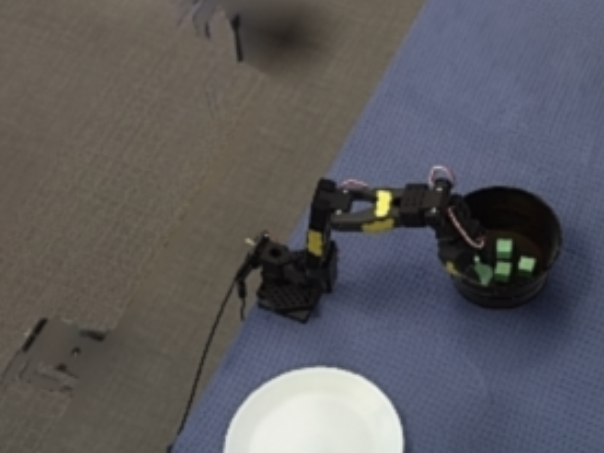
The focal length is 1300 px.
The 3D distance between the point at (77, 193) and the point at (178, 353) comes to 0.50 meters.
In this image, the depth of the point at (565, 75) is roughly 2.09 meters.
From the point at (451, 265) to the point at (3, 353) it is 1.39 meters.
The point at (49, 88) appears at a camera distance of 3.19 meters.
